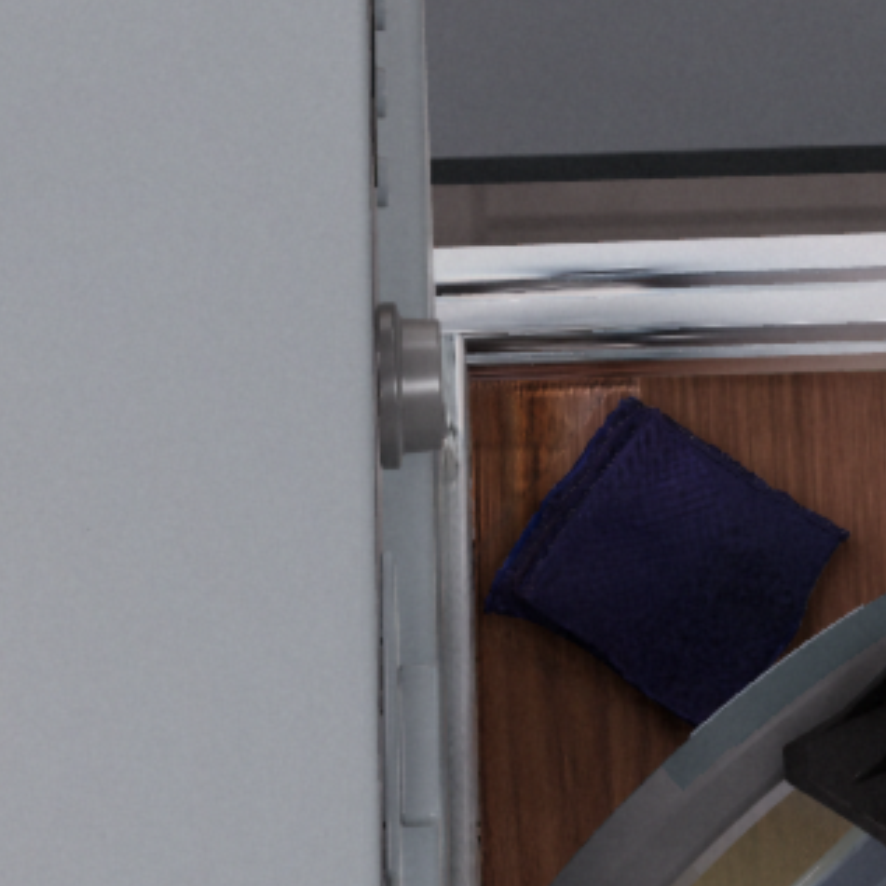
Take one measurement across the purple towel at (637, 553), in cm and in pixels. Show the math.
Real size: about 11.0 cm
Opposite edges: (545, 495), (785, 648)
Size in pixels = sqrt((785 - 545)^2 + (648 - 495)^2) = 285 px
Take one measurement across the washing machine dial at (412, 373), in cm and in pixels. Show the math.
Real size: about 3.9 cm
Opposite edges: (412, 318), (412, 452)
Size in pixels = 452 - 318 = 134 px
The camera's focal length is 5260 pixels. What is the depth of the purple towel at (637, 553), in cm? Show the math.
Distance = focal length * real size / size in pixels = 5260 * 11.0 / 285 = 203.0 cm
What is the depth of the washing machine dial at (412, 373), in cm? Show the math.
Distance = focal length * real size / size in pixels = 5260 * 3.9 / 134 = 153.1 cm
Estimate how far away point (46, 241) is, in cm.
151.8
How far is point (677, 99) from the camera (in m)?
2.229
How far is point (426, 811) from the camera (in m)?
1.485
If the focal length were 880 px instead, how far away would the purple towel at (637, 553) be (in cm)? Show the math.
Distance = focal length * real size / size in pixels = 880 * 11.0 / 285 = 34.0 cm
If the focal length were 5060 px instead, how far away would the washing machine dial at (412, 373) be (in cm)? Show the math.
Distance = focal length * real size / size in pixels = 5060 * 3.9 / 134 = 147.3 cm
